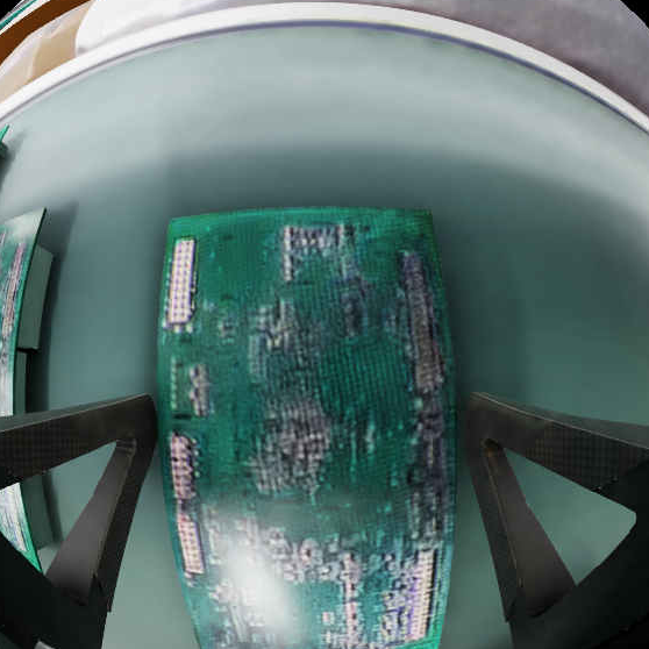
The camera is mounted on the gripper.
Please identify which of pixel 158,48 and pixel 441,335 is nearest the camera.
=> pixel 441,335
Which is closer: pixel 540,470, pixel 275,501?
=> pixel 275,501
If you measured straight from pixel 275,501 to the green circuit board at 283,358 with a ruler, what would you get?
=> 40 mm
